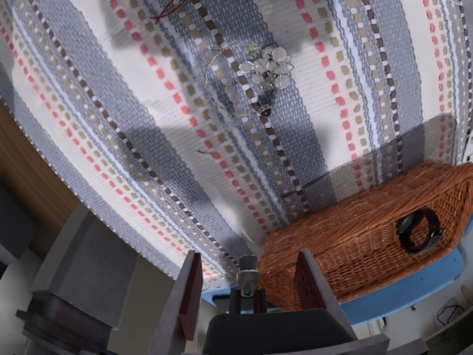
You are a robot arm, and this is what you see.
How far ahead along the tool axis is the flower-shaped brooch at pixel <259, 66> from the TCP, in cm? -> 7.7
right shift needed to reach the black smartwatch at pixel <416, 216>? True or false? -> true
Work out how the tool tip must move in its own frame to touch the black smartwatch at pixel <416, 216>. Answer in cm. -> 23.5 to the right, 3.7 down, 11.3 forward
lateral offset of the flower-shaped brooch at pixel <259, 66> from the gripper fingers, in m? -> 0.010 to the right
